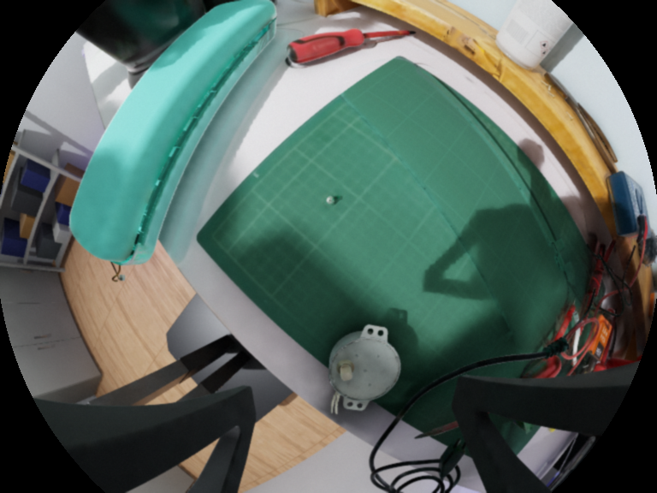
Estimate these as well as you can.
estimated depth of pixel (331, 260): 17 cm
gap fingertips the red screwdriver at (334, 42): 30 cm
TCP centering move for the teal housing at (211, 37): 12 cm left and 25 cm up
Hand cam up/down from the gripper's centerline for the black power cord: Down
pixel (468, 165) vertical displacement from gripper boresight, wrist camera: 13 cm up
